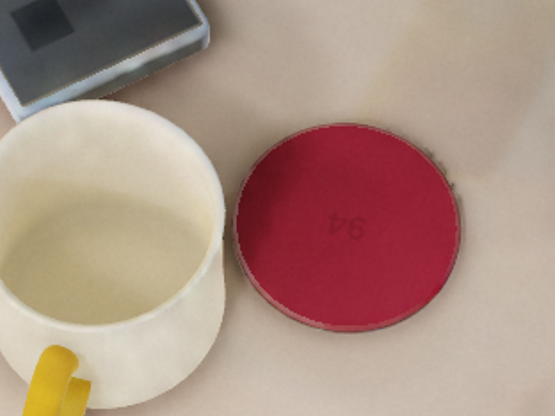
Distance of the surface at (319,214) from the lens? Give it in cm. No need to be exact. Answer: 98
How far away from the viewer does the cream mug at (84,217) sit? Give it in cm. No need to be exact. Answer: 97
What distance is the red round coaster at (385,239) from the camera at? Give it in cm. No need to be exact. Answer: 97
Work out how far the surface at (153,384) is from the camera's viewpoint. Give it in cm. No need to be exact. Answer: 92
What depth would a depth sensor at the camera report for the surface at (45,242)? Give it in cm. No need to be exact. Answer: 97
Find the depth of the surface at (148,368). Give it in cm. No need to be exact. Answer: 91
